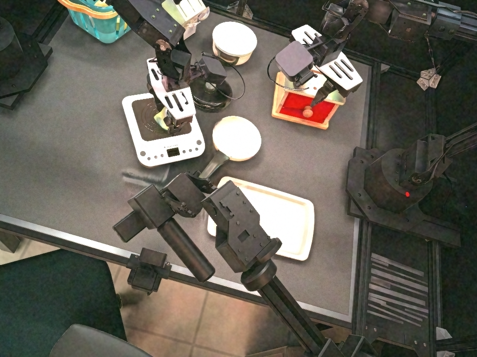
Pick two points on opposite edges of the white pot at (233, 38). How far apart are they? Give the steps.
Physical size ≈ 11.7 cm
Edges: (213, 29), (251, 52)
Size in pixels = √((251 - 213)² + (52 - 29)²) = 44 px
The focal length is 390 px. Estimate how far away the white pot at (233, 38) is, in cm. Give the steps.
Distance from the camera = focal length × physical size / size in pixels = 390 × 11.7 / 44 = 103.7 cm
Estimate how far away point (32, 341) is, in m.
0.83
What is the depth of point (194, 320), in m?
1.43
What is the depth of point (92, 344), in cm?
73.3
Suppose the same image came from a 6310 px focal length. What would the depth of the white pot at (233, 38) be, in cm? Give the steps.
Distance from the camera = focal length × physical size / size in pixels = 6310 × 11.7 / 44 = 1677.9 cm
